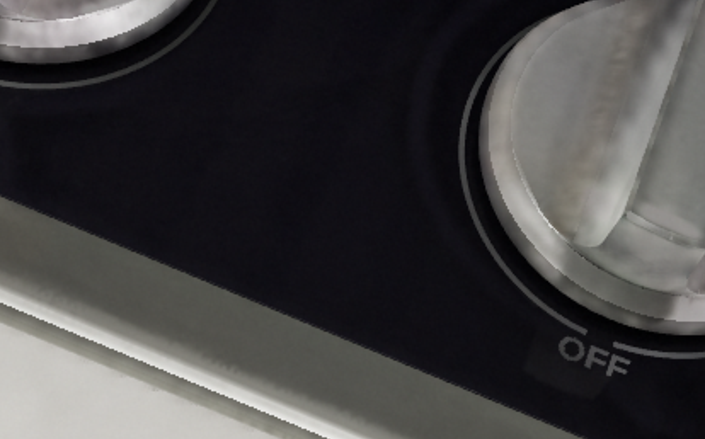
Range to the hob knob seen at 632,104? No need to be exact.
Answer:
0.20 meters
Distance of the hob knob seen at 632,104 relative to the surface at 309,281? No need to be exact.
Answer:
0.04 meters
How far off is the surface at 133,438 from whoever took this picture? No need to be exact.
Answer:
0.19 meters
How far away does the surface at 670,322 sit from the point where this was shot? No need to be exact.
Answer:
0.20 meters
Is the surface at 309,281 less than 0.12 meters away from where the picture was taken? (yes/no)
Answer:
no
Estimate the camera's range to the surface at 11,125. No need to be exact.
Answer:
0.20 meters
The surface at 237,118 — depth? No need to be exact.
Answer:
0.21 meters
